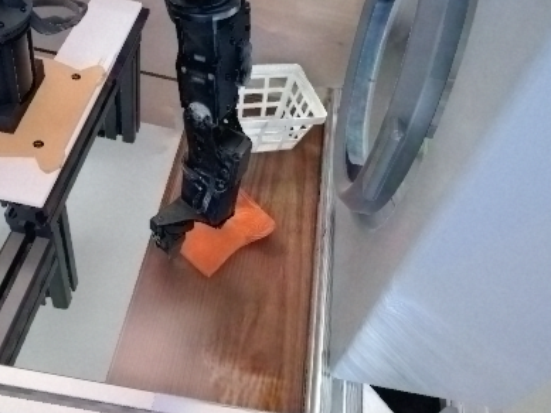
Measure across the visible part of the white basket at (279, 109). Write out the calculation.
Physical size ≈ 10.4 cm
Opposite edges: (262, 65), (294, 146)
Apparent size = √((294 − 262)² + (146 − 65)²) = 87 px
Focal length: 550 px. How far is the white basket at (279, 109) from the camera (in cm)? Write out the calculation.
Distance = focal length × physical size ÷ apparent size = 550 × 10.4 ÷ 87 = 65.7 cm
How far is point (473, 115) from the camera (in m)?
0.264
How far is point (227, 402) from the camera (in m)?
0.466
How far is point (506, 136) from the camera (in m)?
0.244
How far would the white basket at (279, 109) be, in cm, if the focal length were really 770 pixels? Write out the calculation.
Distance = focal length × physical size ÷ apparent size = 770 × 10.4 ÷ 87 = 92.0 cm
